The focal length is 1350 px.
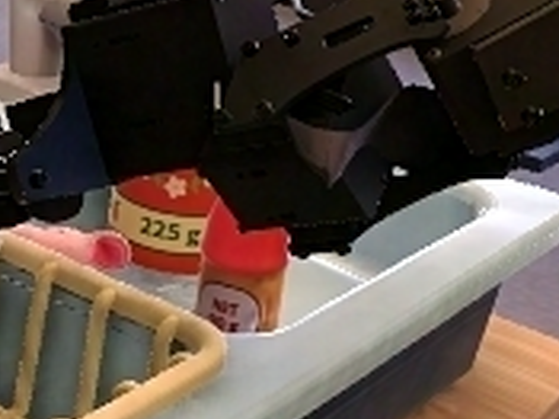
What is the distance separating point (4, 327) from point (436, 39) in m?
0.220

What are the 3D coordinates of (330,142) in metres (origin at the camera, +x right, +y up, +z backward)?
(0.012, 0.015, -0.314)

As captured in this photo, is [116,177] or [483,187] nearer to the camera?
[116,177]

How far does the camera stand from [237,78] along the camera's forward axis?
13.34 inches

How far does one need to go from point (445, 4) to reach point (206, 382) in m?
0.146

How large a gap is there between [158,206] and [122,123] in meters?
0.227

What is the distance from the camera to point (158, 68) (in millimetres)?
357

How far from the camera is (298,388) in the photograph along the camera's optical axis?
1.374 ft

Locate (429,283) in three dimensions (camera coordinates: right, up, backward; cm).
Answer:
(5.5, -2.7, -50.5)

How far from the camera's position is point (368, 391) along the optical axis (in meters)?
0.520

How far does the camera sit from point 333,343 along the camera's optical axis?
1.469 ft

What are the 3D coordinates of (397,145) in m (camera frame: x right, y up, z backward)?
(0.030, 0.016, -0.346)

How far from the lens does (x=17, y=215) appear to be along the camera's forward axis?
14.35 inches

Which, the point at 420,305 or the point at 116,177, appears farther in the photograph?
the point at 420,305

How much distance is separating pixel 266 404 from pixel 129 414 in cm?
4.9

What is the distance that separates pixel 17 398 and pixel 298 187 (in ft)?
0.574

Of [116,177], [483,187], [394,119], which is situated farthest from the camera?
[483,187]

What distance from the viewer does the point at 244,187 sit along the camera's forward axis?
33.9 cm

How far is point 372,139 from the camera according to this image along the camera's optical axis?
0.339 meters

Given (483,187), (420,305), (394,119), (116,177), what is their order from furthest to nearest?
(483,187) > (420,305) > (116,177) > (394,119)

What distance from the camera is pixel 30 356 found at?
0.457 meters

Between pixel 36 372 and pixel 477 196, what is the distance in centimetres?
22.9
